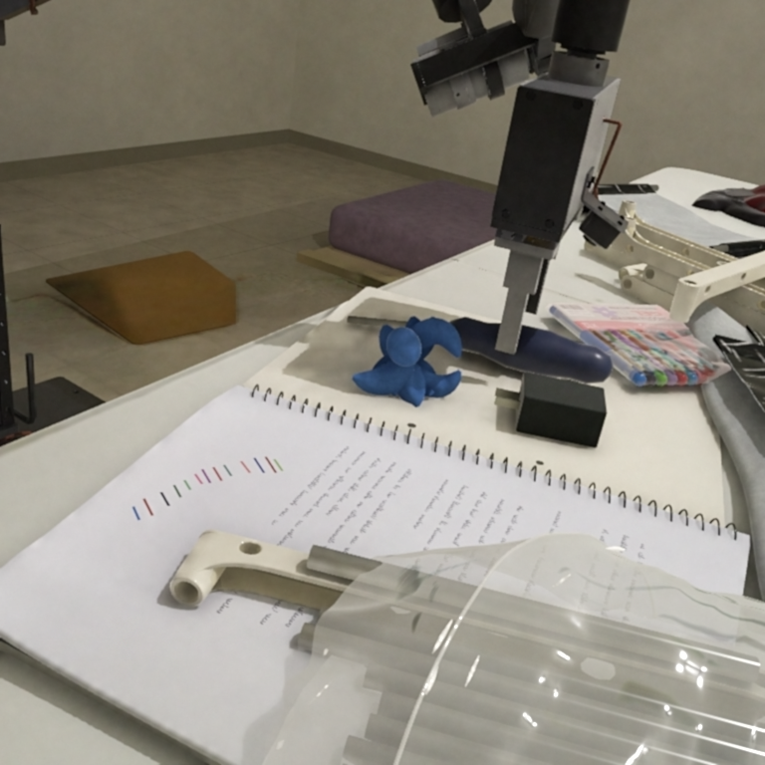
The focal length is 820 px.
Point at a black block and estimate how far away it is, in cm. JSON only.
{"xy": [586, 407], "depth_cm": 50.6}
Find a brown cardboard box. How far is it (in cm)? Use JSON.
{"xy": [147, 326], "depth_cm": 241.0}
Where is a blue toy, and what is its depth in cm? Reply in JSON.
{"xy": [404, 353], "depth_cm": 52.1}
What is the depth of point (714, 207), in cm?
121.3
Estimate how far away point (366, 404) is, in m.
0.524
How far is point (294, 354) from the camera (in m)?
0.575
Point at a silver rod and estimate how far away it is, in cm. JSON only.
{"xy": [340, 562], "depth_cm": 33.3}
